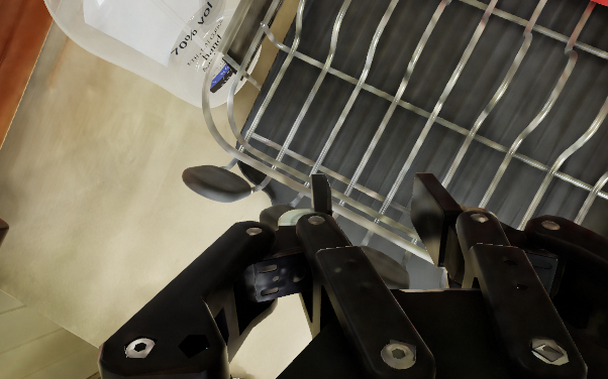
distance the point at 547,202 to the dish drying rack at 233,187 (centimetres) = 24.1
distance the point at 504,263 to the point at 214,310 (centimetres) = 6.7
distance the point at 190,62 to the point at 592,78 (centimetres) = 30.1
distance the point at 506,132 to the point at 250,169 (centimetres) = 21.1
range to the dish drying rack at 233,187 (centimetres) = 26.8
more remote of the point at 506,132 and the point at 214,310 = point at 506,132
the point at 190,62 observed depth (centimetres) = 29.3
